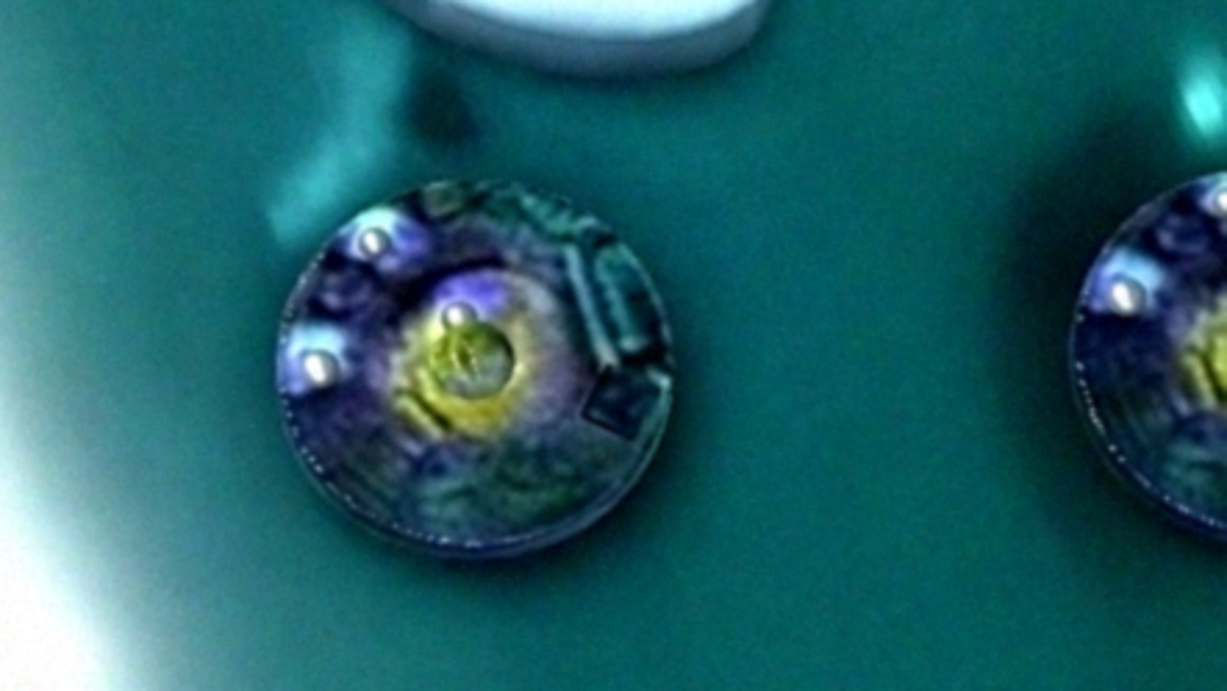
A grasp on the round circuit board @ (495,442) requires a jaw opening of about 4.0 centimeters.
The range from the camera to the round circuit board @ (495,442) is 48.7 centimeters.
